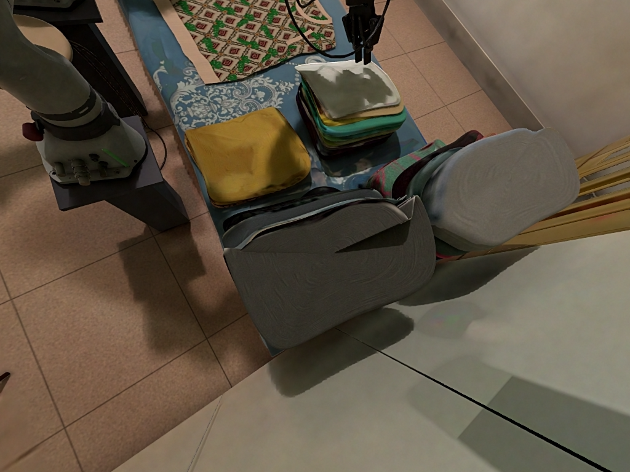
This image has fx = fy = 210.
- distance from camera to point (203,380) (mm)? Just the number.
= 862
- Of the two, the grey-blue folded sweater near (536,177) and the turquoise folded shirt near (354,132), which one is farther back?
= turquoise folded shirt
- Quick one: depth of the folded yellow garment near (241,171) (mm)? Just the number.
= 620
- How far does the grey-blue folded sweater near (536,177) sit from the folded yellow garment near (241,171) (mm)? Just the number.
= 687
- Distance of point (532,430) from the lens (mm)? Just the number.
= 204
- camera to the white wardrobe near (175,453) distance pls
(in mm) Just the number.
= 566
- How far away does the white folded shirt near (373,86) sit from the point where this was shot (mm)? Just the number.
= 683
